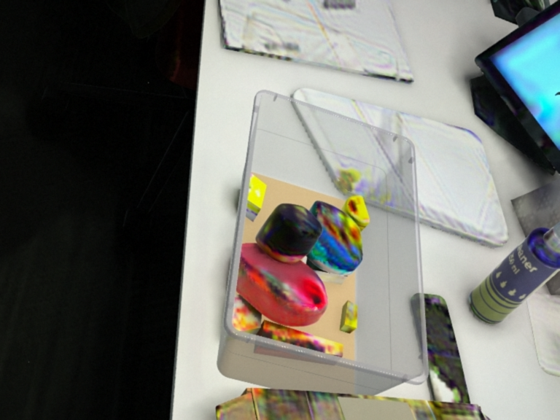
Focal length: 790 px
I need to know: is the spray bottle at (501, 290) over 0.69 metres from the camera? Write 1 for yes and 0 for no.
1
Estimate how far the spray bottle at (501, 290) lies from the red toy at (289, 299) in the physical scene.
0.279 metres.
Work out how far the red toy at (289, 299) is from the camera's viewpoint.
0.786 metres.
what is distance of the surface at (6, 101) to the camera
1.860 metres.
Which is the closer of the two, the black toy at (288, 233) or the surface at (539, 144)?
The black toy at (288, 233).
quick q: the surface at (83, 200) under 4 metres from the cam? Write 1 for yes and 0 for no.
1
